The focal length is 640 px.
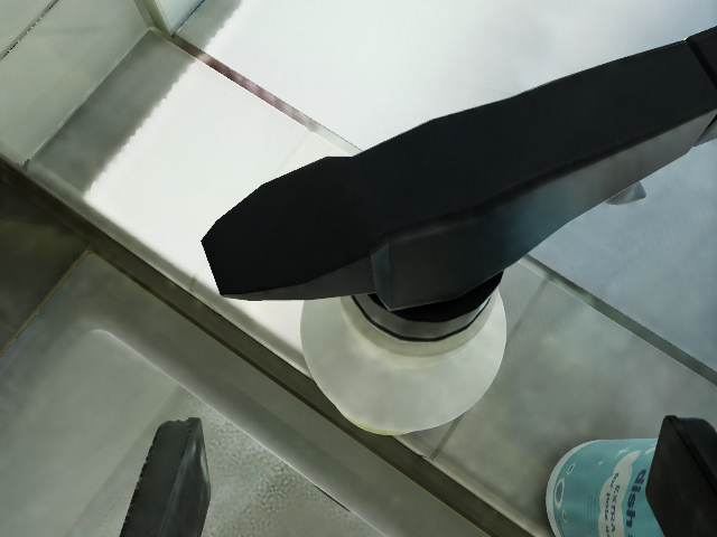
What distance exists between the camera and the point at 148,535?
0.093m

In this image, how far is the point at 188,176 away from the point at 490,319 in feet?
0.719

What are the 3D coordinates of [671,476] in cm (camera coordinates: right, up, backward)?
(5.6, -3.7, -11.4)

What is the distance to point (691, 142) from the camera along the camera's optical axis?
0.337ft

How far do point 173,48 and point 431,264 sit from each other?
329 mm

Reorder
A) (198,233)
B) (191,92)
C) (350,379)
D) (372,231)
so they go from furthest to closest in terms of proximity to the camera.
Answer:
(191,92), (198,233), (350,379), (372,231)

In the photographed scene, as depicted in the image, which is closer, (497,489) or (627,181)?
(627,181)

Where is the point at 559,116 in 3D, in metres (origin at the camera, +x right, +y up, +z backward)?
(0.029, 0.022, -0.093)

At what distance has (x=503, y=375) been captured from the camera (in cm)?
32.5

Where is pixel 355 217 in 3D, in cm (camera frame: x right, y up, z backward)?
(0.0, 0.7, -8.8)

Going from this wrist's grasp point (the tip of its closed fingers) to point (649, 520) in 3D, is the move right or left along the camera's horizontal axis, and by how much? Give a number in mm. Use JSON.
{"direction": "right", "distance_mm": 75}

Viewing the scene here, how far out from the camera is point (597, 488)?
0.242 m

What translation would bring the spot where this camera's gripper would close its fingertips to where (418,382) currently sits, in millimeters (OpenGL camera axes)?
(4, -4, -54)

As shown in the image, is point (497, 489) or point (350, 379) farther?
point (497, 489)

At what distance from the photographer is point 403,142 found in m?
0.091

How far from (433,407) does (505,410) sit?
140 millimetres

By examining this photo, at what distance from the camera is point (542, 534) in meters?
0.308

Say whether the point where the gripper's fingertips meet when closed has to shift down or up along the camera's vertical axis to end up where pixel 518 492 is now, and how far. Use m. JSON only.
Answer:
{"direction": "down", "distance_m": 0.080}

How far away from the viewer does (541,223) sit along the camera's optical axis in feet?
0.343

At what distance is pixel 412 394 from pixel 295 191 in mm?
113

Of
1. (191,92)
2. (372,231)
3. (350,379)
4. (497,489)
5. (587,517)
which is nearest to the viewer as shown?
(372,231)

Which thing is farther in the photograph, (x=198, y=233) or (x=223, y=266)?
(x=198, y=233)

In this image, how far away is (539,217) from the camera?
0.102 m

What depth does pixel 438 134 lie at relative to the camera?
0.091 m

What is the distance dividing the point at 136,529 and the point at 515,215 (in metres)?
0.073

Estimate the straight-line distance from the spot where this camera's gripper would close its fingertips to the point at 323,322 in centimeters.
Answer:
7.1

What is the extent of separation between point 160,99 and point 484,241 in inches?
12.41
